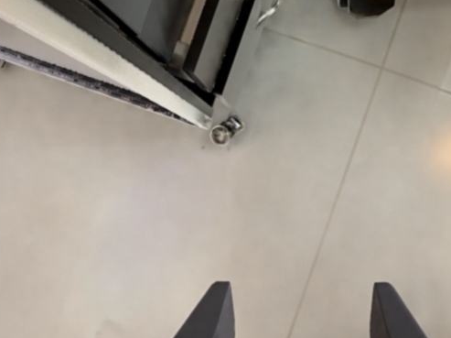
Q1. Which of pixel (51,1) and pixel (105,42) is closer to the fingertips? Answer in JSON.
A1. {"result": "pixel (51,1)"}

